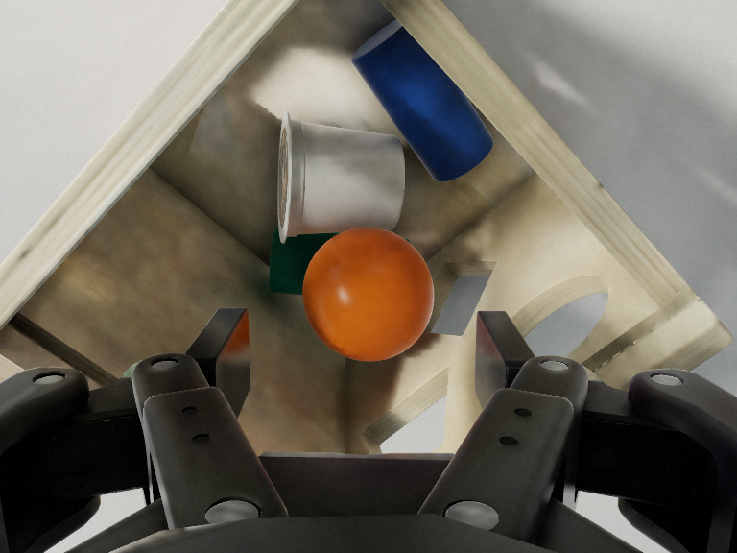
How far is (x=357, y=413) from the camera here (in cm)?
26.5

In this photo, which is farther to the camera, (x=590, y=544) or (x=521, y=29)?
(x=521, y=29)

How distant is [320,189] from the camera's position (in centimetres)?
24.4

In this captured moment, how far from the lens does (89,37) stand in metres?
0.264

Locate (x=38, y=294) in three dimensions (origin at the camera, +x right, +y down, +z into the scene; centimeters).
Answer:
(-9.2, 0.5, 18.8)

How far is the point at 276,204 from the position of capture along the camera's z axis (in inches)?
11.55

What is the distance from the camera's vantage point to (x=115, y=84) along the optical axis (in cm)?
27.3

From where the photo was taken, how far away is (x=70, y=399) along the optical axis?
11.3 centimetres

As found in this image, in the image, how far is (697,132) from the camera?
0.947ft

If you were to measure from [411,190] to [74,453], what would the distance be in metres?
0.201

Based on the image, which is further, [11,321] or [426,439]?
[426,439]

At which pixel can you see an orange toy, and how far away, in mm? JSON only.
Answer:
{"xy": [360, 277], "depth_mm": 232}

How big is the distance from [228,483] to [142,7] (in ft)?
0.766

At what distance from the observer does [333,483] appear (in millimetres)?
90

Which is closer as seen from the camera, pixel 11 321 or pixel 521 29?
pixel 11 321

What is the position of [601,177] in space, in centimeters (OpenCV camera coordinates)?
(10.3, -4.4, 29.7)

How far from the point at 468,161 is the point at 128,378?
16.4 centimetres
